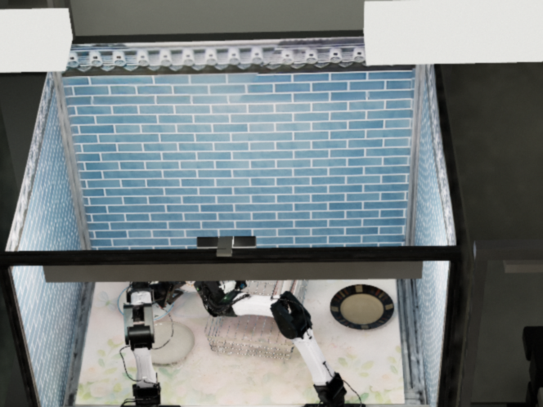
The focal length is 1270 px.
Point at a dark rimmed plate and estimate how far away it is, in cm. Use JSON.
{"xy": [355, 301], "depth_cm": 458.6}
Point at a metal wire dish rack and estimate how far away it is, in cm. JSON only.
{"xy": [210, 337], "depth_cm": 434.6}
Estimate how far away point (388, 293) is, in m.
4.618
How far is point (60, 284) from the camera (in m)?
4.312
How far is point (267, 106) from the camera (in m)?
4.342
